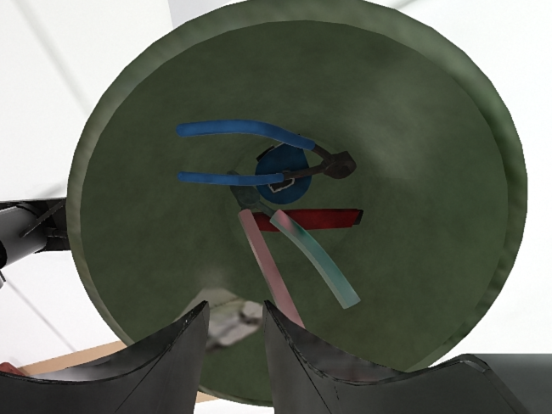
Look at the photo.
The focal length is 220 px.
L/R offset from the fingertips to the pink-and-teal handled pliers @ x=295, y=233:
5.9 cm right.
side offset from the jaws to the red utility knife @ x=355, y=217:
13.9 cm right.
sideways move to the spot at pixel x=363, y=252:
13.9 cm right.
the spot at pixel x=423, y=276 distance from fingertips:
14.7 cm.
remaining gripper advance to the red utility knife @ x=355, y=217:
14.7 cm.
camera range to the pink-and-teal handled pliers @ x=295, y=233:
23.3 cm.
